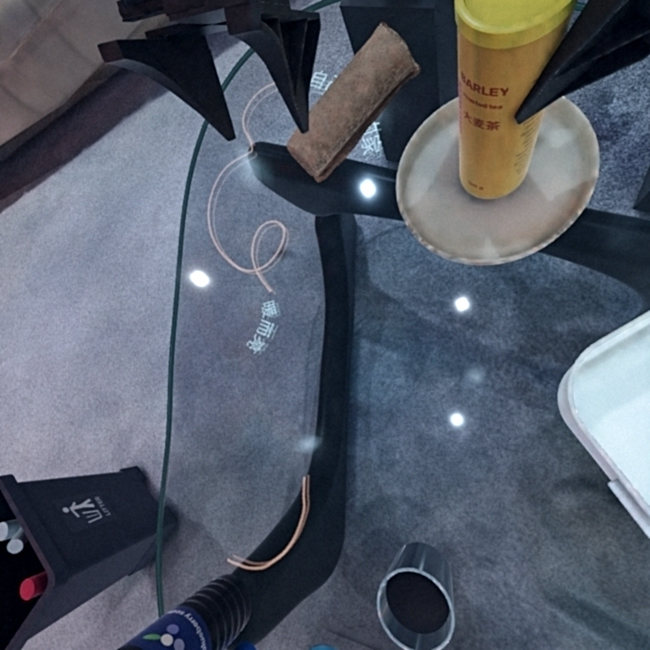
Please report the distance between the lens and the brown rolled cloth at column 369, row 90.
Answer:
43.2 centimeters
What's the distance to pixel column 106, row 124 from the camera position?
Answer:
125.2 centimeters
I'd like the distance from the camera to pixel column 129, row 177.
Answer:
116.9 centimeters
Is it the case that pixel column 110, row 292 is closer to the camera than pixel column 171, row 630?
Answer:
no
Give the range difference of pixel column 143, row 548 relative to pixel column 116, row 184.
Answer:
-36.0 centimeters
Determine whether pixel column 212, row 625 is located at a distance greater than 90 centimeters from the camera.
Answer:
no
